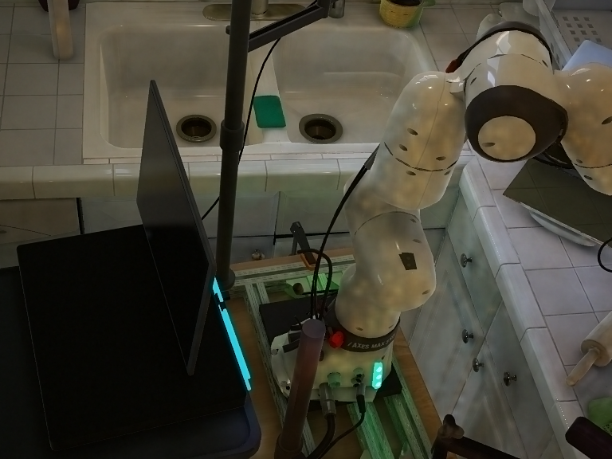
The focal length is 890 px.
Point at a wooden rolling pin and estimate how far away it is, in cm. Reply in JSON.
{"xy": [598, 344], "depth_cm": 156.6}
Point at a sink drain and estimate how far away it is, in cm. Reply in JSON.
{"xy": [183, 129], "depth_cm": 224.2}
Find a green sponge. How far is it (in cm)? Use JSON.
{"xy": [268, 115], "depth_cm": 199.0}
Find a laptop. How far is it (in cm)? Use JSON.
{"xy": [120, 329], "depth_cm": 136.5}
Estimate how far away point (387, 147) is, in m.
1.207
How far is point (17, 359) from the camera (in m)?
1.358
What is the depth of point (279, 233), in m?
2.013
